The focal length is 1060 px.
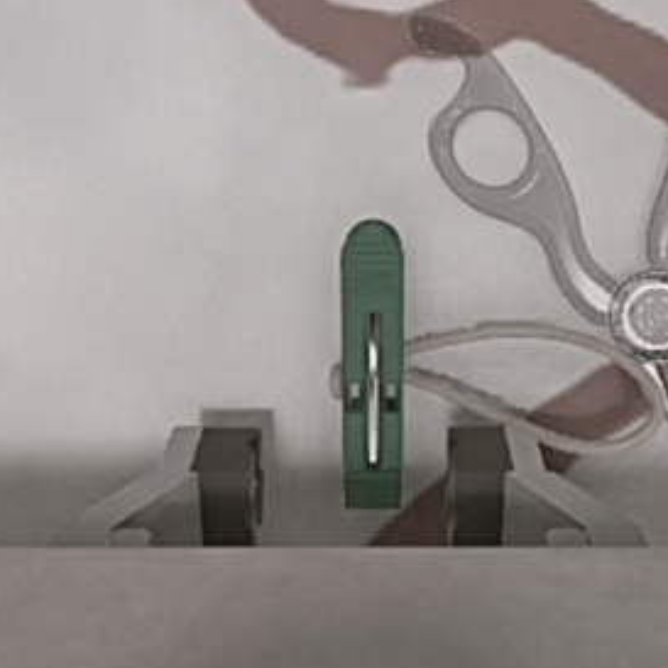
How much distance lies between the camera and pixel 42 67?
20.6cm

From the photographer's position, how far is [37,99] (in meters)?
0.206

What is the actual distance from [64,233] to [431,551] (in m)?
0.107

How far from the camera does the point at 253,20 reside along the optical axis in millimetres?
202

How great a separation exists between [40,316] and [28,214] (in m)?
0.020

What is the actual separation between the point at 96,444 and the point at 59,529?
0.055m

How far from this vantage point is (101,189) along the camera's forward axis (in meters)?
0.206

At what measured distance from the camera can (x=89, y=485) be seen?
20.7 centimetres

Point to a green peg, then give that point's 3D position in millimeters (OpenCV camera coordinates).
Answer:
(368,253), at (6, -14, 178)

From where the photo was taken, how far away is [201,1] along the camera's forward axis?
20.2 centimetres

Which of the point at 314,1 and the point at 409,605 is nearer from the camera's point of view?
the point at 409,605

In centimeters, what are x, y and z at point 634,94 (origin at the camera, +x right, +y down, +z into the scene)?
(5.8, -4.6, 20.1)

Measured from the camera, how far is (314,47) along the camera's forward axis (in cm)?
20.2

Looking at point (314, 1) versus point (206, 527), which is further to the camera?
point (314, 1)

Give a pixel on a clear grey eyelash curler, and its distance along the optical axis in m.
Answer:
(649, 329), 0.186 m

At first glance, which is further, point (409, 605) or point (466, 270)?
point (466, 270)

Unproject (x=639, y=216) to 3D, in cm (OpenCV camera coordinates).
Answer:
(5.9, -2.3, 20.1)

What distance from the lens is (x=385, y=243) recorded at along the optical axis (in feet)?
0.581
